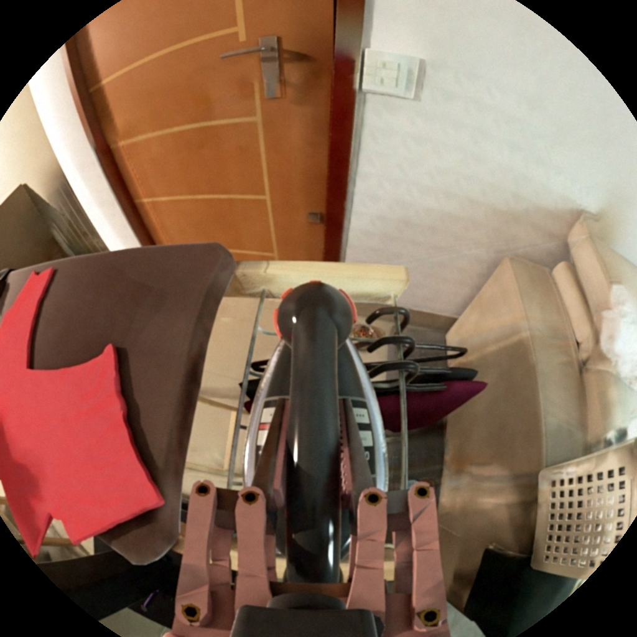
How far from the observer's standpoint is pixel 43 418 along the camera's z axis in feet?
0.521

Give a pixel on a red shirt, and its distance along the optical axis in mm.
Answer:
(68, 441), 152 mm

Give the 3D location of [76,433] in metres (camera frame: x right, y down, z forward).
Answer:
(-0.242, 0.115, 0.158)

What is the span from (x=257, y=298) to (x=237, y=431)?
4.018 feet

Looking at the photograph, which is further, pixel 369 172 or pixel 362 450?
pixel 369 172

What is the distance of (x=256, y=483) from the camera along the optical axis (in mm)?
84

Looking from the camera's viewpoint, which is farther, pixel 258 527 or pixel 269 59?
pixel 269 59

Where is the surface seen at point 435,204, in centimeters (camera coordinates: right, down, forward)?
(37.9, -36.9, 71.9)

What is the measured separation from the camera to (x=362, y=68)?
0.414 metres

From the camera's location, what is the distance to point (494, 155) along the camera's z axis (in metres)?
0.514

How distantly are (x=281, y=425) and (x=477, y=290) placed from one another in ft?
3.785

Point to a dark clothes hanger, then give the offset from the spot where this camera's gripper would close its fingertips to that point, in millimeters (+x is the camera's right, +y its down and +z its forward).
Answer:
(451, 356), offset (255, 19, 304)

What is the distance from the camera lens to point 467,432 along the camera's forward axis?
2.621ft

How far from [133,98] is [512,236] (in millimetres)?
1459

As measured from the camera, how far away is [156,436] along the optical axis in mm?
174

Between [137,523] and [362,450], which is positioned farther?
[137,523]

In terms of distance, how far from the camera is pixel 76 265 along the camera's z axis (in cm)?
29.2

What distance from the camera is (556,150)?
403 mm

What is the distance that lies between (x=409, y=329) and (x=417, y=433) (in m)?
0.536
